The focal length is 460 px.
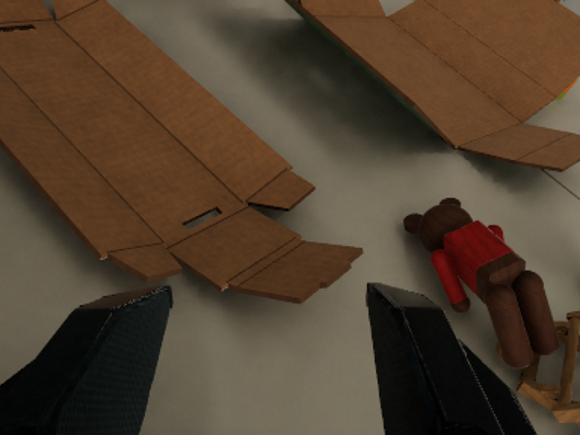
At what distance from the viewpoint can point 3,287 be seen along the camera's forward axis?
16.6 cm

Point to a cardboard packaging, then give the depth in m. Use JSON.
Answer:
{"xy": [450, 49], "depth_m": 0.486}

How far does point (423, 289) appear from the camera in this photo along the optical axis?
0.788 ft

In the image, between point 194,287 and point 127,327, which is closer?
point 127,327

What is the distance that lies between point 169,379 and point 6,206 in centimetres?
9.8

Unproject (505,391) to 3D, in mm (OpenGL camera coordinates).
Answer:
(33, -26, -69)

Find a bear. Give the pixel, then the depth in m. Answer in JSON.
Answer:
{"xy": [515, 333], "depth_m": 0.206}

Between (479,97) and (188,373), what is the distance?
394 mm

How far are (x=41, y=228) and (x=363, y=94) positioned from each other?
262 mm

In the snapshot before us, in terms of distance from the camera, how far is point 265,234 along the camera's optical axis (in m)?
0.213

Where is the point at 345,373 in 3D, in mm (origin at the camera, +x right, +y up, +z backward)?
(23, -64, -190)

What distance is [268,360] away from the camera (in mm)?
182

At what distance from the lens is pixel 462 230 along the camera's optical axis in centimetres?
23.0

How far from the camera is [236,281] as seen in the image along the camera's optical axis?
0.184 meters

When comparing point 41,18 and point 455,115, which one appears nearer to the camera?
point 41,18

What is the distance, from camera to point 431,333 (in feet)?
0.237

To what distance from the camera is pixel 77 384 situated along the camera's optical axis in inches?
2.56

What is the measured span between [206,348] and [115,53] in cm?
18.8

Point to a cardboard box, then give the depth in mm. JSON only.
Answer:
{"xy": [129, 130], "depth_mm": 239}

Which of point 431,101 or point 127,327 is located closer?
point 127,327
